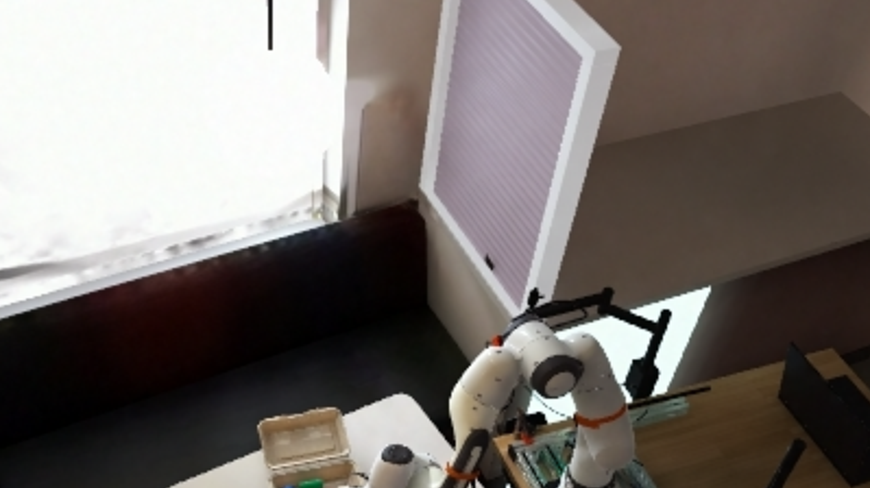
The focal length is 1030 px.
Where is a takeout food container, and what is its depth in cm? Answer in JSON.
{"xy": [297, 449], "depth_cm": 275.3}
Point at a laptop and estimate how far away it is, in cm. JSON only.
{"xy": [812, 395], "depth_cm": 292.1}
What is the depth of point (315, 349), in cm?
339.7
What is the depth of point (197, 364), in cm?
322.1
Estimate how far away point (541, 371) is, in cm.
216.4
